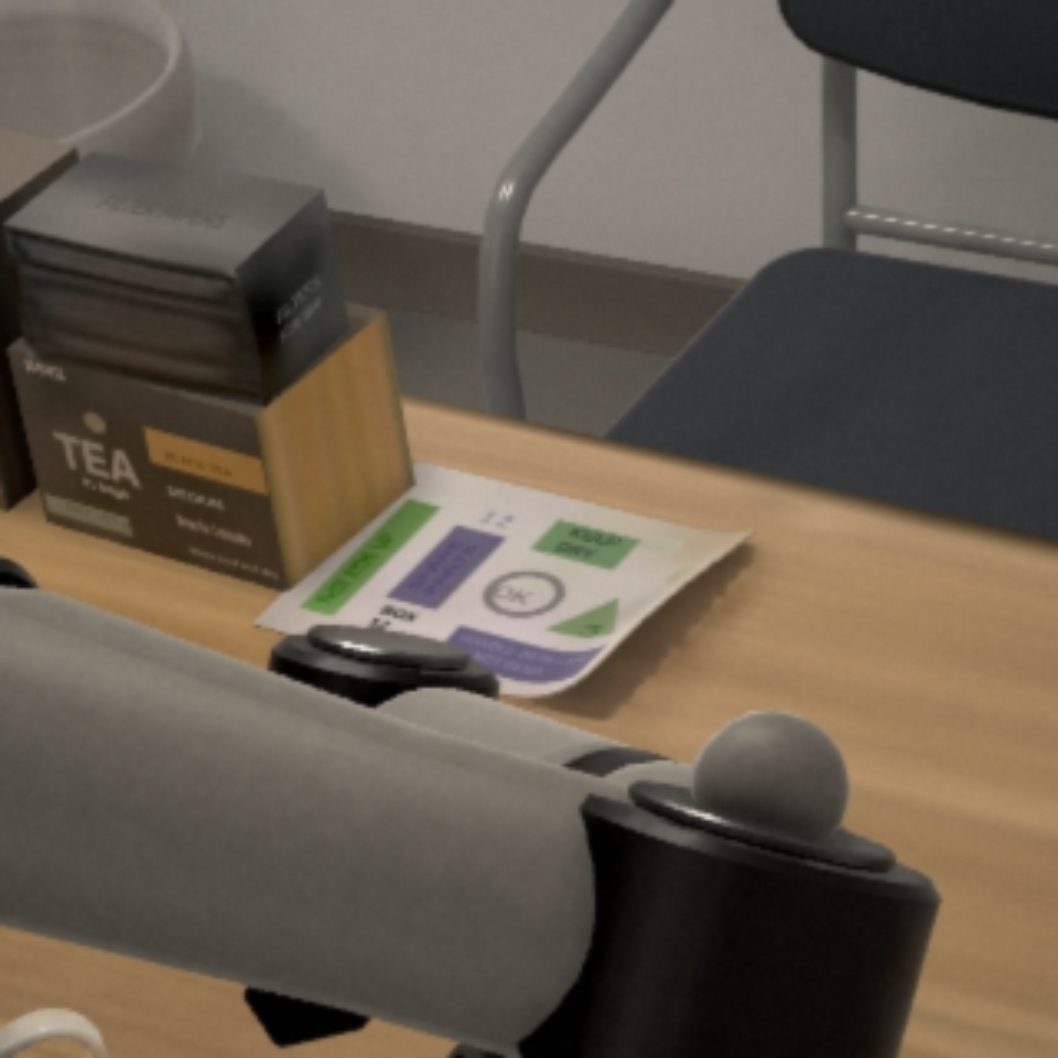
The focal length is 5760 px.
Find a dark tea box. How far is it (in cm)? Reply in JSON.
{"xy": [160, 451], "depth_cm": 255.4}
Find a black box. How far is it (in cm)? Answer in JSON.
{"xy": [223, 246], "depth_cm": 248.7}
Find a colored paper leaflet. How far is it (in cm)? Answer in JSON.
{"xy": [580, 567], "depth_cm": 253.6}
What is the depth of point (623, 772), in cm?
142.0
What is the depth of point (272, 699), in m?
1.32
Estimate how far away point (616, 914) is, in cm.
128.6
